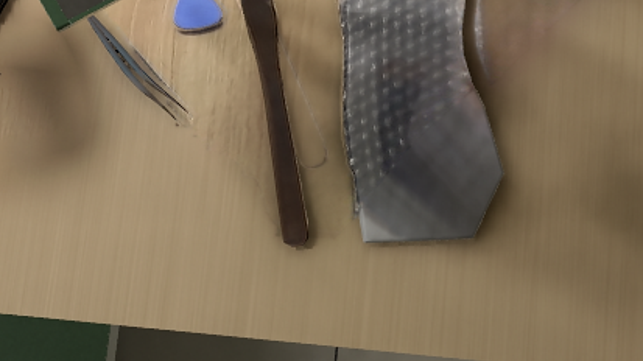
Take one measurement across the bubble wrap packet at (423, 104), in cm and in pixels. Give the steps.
Real size ≈ 9.5 cm
Opposite edges: (341, 109), (482, 102)
Size in pixels = √((482 − 341)² + (109 − 102)²) = 141 px
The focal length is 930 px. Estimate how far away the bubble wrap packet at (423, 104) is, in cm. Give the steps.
Distance from the camera = focal length × real size / size in pixels = 930 × 9.5 / 141 = 62.7 cm
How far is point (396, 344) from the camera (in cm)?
60.2
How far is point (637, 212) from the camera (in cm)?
63.4
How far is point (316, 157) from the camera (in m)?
0.61
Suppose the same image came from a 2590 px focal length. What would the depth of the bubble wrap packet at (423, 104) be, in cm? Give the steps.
Distance from the camera = focal length × real size / size in pixels = 2590 × 9.5 / 141 = 174.5 cm
